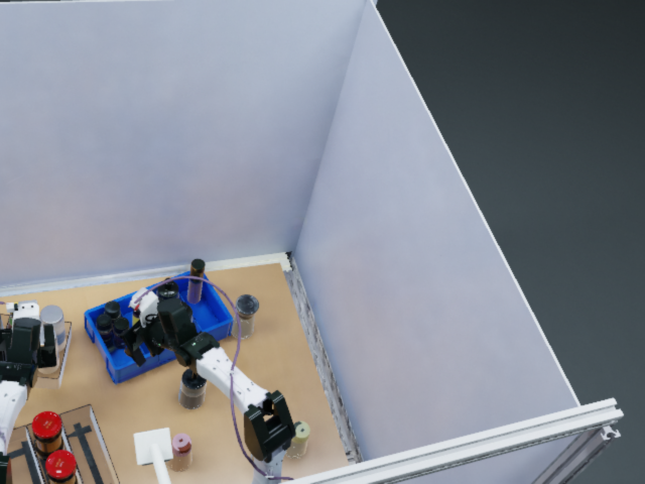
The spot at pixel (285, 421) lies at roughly 176 cm from the camera.
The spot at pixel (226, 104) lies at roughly 201 cm from the camera.
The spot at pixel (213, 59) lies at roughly 189 cm from the camera.
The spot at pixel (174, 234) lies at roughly 235 cm from the camera.
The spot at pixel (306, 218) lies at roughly 245 cm from the camera.
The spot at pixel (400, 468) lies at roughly 112 cm from the camera.
